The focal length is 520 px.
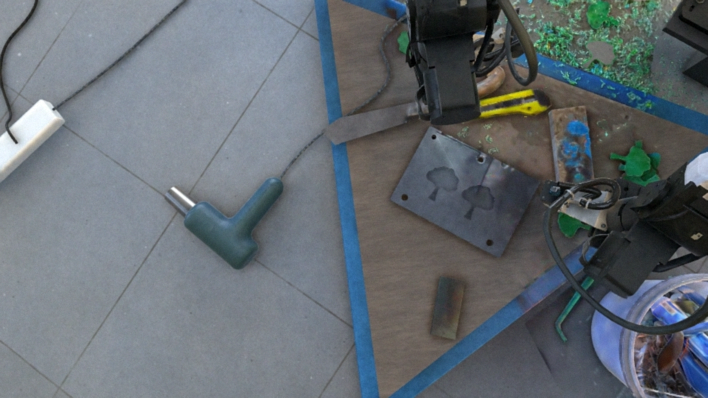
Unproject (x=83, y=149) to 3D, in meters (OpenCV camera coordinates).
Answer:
(-0.518, -0.095, 0.991)

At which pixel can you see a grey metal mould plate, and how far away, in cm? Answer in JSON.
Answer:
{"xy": [500, 198], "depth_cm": 83.7}

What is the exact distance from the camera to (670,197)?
0.512 m

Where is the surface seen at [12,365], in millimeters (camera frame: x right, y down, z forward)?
(-637, 311, 967)

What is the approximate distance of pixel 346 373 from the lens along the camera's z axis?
90.3 cm

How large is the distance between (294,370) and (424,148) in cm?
44.8

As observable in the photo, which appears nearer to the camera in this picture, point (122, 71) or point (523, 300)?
point (523, 300)

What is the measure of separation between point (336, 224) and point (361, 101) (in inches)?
8.72

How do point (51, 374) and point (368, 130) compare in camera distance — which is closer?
point (368, 130)

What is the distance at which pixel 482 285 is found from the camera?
846 millimetres

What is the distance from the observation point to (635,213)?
1.967 feet

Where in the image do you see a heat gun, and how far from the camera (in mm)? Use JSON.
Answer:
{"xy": [201, 217], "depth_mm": 894}

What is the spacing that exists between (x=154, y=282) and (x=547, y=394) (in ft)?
2.356

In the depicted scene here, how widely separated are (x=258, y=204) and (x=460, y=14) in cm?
52.1

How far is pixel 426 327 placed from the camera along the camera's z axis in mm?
849

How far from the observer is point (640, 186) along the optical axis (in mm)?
693

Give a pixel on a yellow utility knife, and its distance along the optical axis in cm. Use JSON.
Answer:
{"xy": [534, 101], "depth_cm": 85.0}

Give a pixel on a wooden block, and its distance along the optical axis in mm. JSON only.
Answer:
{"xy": [576, 159], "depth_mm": 827}

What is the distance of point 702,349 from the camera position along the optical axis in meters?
0.743

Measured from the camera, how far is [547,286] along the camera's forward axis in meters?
0.842
